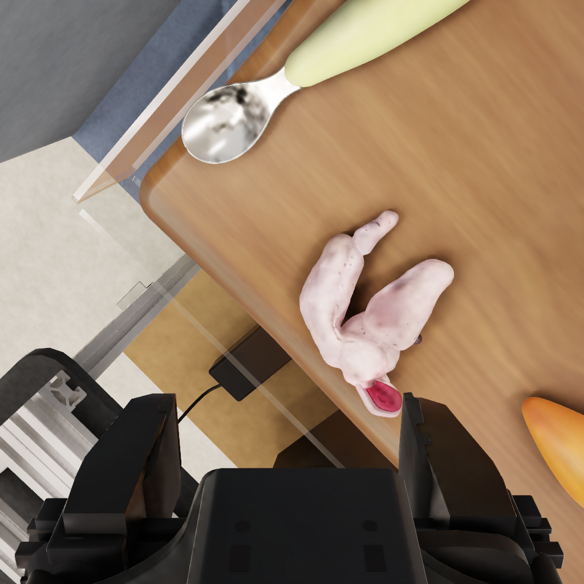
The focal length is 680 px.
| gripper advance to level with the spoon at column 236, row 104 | 13.5 cm |
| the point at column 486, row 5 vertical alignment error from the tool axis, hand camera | Up 9.2 cm |
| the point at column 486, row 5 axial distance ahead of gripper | 11.9 cm |
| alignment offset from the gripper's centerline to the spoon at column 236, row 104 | Left 2.1 cm / up 5.6 cm |
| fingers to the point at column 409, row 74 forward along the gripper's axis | 12.3 cm |
